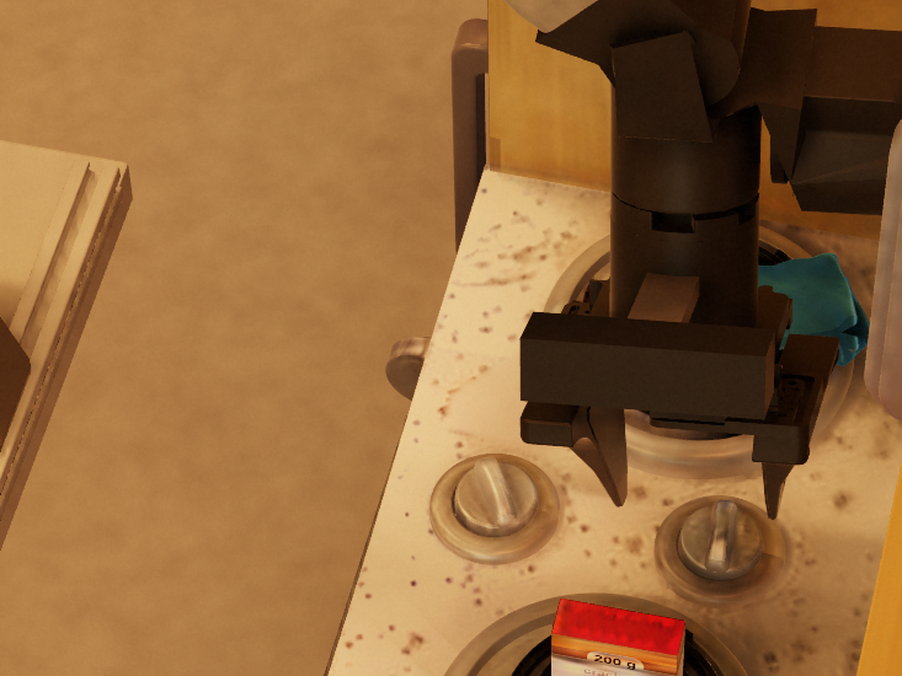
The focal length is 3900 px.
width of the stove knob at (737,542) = 0.1 feet
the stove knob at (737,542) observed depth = 5.3 feet
